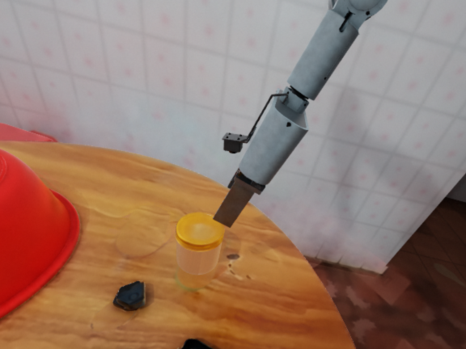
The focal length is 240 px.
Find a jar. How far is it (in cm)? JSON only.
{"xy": [202, 259], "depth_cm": 42.6}
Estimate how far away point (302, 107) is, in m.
0.297
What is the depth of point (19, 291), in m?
0.353
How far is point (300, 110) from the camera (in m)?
0.299
